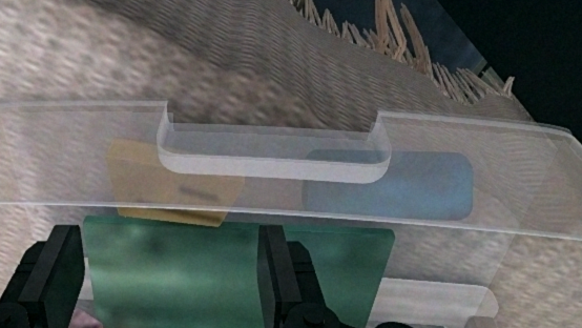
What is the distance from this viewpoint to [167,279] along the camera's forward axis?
0.690ft

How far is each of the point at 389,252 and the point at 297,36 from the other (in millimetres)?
105

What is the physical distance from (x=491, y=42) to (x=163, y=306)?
0.27 m

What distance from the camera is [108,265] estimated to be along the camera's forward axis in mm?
204

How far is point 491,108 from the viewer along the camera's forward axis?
30.5cm

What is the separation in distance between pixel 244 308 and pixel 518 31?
24.5cm

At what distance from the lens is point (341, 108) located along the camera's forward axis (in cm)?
21.3

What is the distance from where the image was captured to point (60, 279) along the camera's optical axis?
131mm

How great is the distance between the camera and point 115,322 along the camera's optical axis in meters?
0.23

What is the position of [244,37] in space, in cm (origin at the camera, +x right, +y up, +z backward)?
(-1.9, 5.0, -20.2)

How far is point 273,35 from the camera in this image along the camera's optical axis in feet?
0.71

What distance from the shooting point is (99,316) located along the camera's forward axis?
224mm

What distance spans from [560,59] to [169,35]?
0.23m

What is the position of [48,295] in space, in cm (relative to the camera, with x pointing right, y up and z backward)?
(-6.2, -3.4, -12.2)

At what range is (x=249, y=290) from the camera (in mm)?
216

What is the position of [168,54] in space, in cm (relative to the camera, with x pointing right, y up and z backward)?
(-4.2, 3.8, -16.9)
